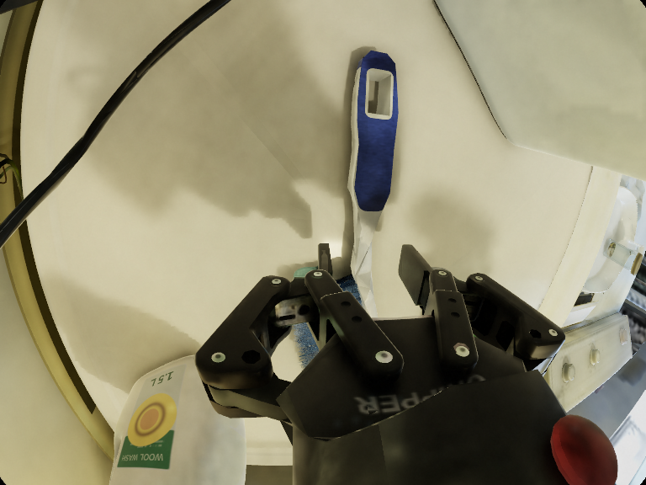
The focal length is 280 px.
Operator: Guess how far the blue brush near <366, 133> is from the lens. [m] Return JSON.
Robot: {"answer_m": 0.149}
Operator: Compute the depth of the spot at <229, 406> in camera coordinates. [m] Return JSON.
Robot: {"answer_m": 0.076}
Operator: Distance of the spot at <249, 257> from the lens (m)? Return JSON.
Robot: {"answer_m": 0.188}
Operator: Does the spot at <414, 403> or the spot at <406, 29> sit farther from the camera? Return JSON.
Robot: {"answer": "spot at <406, 29>"}
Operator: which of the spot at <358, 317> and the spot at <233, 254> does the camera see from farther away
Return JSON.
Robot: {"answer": "spot at <233, 254>"}
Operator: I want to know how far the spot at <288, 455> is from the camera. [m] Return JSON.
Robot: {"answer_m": 0.313}
